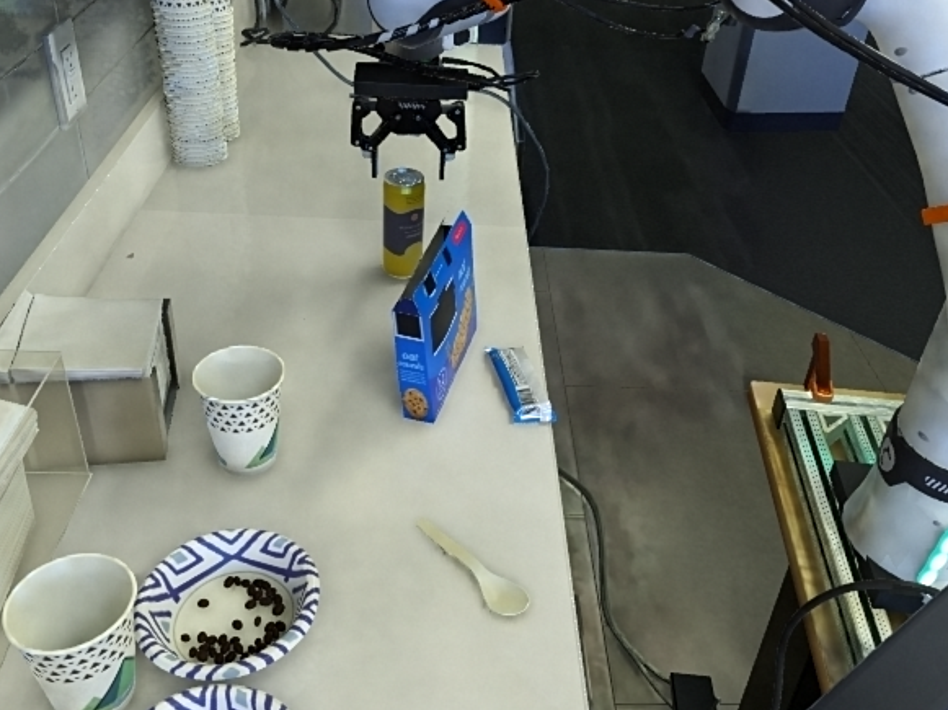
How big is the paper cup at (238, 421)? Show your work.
Actual span ≈ 13.2 cm
Edges: (238, 346), (238, 476)
Apparent span = 476 − 346 = 130 px
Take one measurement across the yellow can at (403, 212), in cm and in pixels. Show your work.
Actual span ≈ 15.0 cm
Edges: (401, 277), (405, 168)
Apparent span = √((405 − 401)² + (277 − 168)²) = 109 px
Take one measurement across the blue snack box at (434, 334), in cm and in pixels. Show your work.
Actual span ≈ 22.2 cm
Edges: (434, 235), (434, 420)
Apparent span = 420 − 235 = 185 px
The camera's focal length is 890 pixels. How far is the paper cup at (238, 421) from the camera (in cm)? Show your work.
Distance = focal length × actual span ÷ apparent span = 890 × 13.2 ÷ 130 = 90.4 cm
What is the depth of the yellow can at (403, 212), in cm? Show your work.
Distance = focal length × actual span ÷ apparent span = 890 × 15.0 ÷ 109 = 122.5 cm
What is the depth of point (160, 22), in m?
1.36
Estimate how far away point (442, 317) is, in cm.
99.0
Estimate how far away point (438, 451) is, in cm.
96.8
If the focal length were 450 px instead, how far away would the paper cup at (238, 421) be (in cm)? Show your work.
Distance = focal length × actual span ÷ apparent span = 450 × 13.2 ÷ 130 = 45.7 cm
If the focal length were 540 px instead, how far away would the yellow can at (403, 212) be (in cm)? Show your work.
Distance = focal length × actual span ÷ apparent span = 540 × 15.0 ÷ 109 = 74.3 cm
